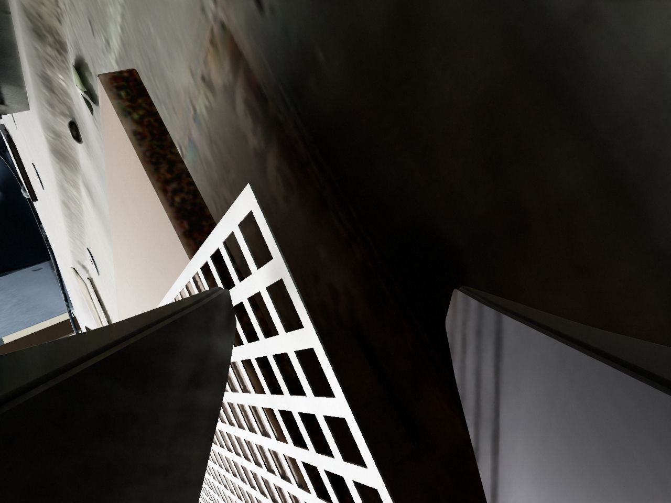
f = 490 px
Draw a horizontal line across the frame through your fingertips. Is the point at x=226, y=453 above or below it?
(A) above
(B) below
B
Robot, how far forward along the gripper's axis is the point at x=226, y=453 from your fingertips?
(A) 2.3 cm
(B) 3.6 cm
A
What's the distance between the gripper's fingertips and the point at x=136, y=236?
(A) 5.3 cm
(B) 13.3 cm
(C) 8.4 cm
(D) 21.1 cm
B
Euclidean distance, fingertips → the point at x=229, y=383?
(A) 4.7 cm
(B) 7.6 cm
B
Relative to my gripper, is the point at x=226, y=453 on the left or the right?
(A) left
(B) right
A
